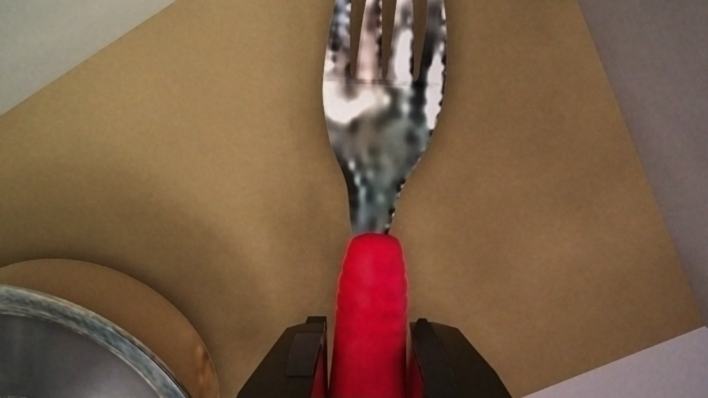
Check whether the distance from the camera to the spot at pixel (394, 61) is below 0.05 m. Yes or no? No.
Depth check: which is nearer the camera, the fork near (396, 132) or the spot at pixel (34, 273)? The fork near (396, 132).
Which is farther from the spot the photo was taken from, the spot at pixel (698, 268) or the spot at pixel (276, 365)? The spot at pixel (698, 268).
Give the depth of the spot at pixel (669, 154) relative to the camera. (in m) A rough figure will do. 0.11 m.
